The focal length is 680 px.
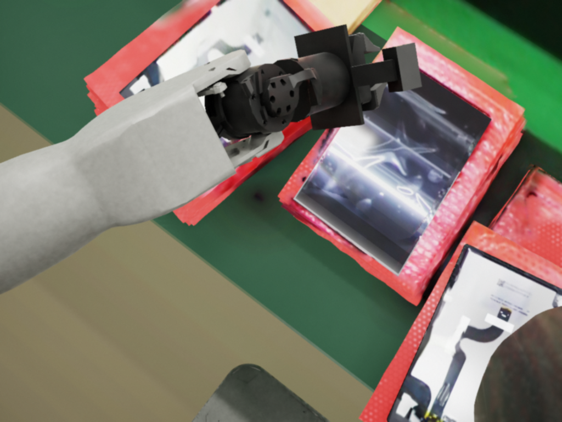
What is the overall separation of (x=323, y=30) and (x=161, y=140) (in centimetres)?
22.7

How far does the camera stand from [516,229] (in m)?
0.88

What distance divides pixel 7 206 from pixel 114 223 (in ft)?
0.29

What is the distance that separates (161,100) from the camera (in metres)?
0.57

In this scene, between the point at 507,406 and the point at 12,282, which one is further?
the point at 12,282

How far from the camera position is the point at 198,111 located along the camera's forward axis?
22.85 inches

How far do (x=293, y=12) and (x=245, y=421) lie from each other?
2.642 ft

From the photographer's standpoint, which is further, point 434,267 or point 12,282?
point 434,267

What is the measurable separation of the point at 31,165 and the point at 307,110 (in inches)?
10.14

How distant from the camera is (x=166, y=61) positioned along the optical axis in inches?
33.58

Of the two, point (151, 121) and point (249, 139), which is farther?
point (249, 139)

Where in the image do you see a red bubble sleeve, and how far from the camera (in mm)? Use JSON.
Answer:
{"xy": [500, 132], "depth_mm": 865}

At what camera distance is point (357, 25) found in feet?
3.27

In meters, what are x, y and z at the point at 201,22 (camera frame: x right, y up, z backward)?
(-0.102, 0.241, -0.870)

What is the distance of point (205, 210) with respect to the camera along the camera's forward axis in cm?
90.7

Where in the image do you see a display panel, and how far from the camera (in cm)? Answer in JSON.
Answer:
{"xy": [408, 159], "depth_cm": 85.1}

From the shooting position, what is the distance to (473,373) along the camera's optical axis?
2.661ft

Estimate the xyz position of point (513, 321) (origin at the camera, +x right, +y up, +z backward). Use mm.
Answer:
(284, -135, -829)

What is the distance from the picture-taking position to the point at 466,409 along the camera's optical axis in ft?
2.62
